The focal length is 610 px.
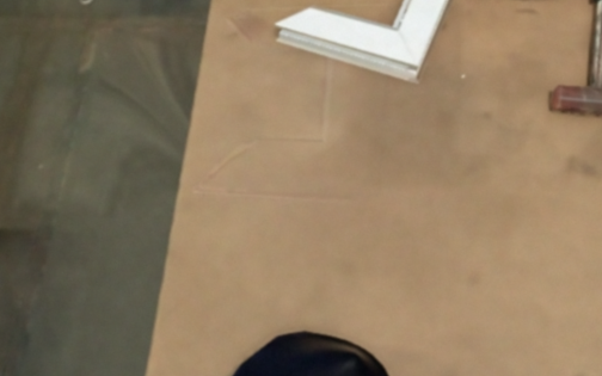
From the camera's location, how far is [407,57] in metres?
0.760

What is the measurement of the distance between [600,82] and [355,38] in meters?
0.289

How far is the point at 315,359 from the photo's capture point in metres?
0.628

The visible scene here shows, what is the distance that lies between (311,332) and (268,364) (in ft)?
0.206

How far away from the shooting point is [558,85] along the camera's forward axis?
2.420 ft

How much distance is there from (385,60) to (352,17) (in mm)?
70

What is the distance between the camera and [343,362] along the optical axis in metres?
0.617

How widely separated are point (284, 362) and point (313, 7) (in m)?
0.451

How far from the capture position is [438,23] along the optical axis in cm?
80.5

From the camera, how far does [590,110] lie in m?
0.728

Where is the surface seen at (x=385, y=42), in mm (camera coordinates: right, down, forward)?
(104, -183, 770)

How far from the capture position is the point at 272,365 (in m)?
0.651

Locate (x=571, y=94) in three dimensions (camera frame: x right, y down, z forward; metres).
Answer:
(0.310, -0.108, 0.726)

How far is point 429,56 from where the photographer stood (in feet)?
2.616

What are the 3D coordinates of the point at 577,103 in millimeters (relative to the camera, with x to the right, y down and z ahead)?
(316, -98, 725)

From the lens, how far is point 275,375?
0.641 m
